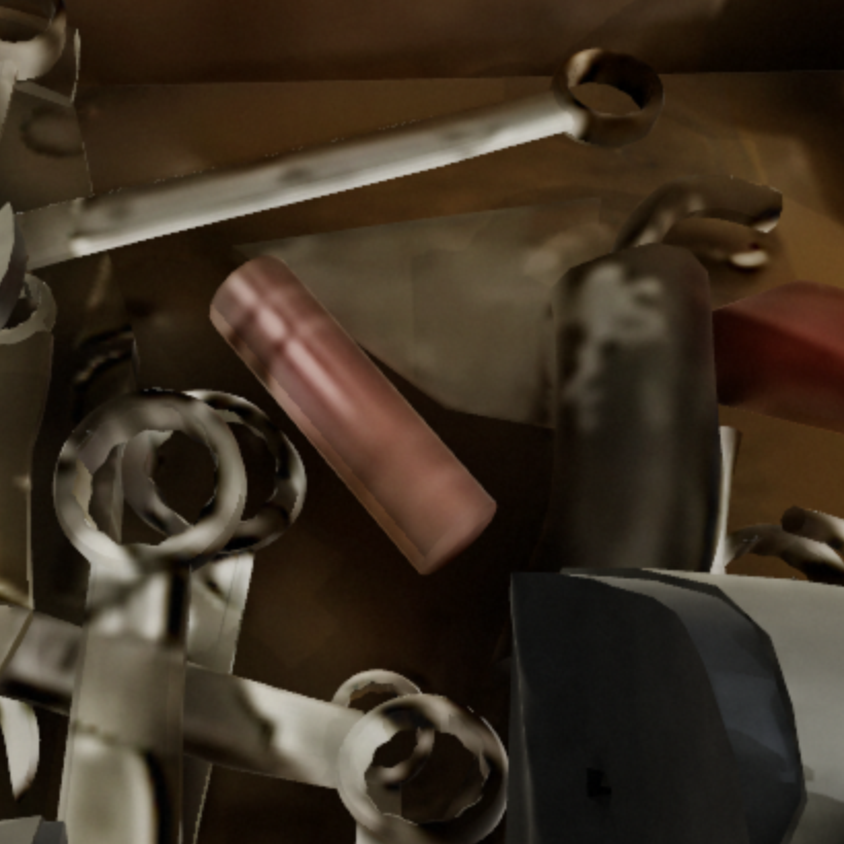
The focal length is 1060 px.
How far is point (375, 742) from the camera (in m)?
0.159
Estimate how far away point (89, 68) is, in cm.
26.6
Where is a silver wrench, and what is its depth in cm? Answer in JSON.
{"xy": [110, 227], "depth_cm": 21.9}
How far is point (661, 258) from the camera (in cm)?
19.0
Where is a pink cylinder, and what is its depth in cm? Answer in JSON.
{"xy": [328, 398], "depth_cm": 18.9}
